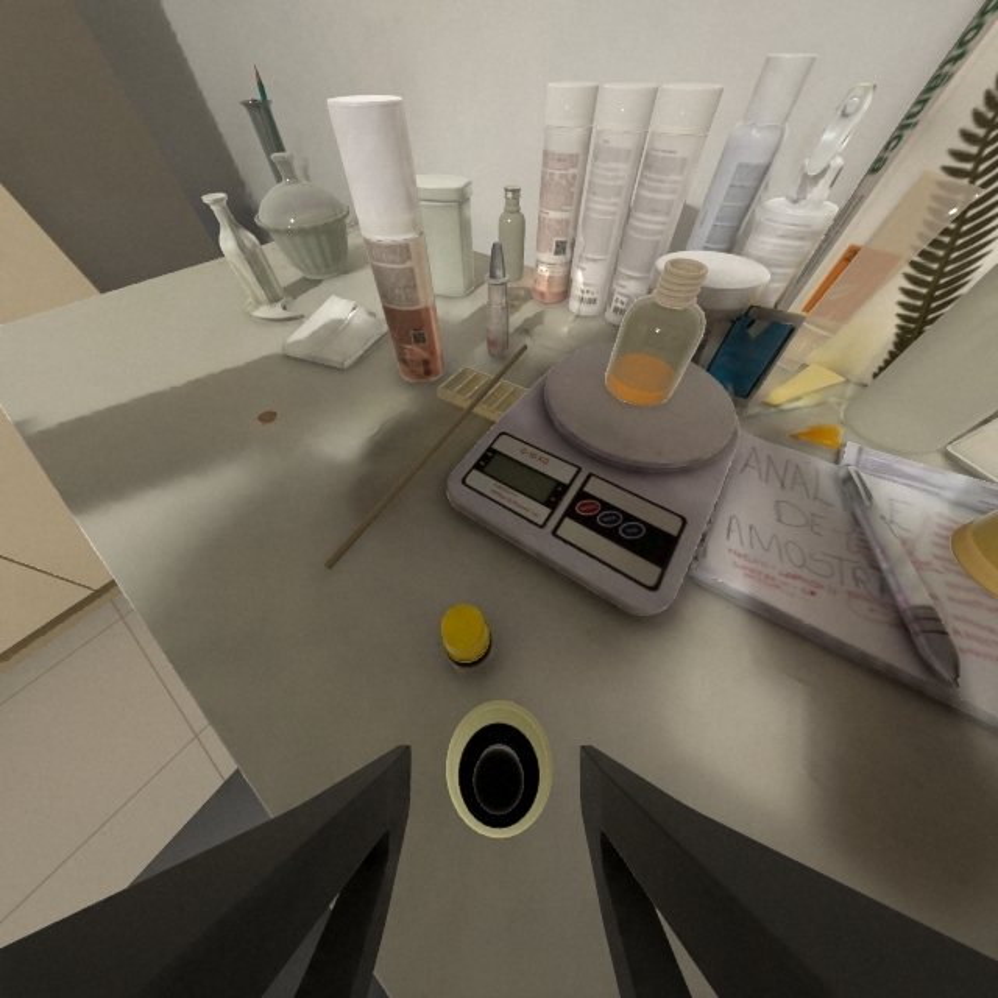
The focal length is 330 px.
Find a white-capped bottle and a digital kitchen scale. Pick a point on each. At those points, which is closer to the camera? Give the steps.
White-capped bottle: pixel (562, 176), depth: about 33.9 cm
Digital kitchen scale: pixel (582, 465), depth: about 23.8 cm
Depths: 23.8 < 33.9
Answer: digital kitchen scale
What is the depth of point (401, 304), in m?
0.27
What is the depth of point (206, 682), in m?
0.18
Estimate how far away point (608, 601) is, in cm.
20.5
